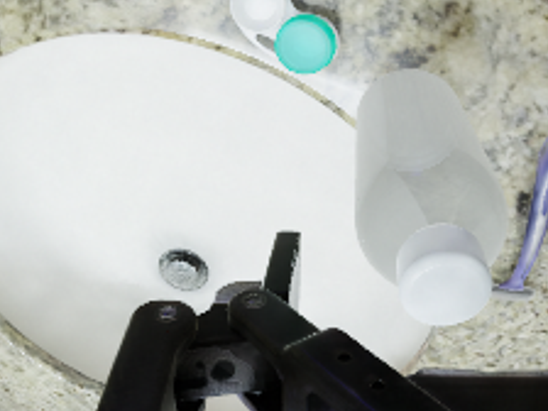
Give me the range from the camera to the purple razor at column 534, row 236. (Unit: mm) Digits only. 291
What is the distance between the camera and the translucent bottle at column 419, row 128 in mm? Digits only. 199
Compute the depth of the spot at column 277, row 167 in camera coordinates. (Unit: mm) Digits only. 478
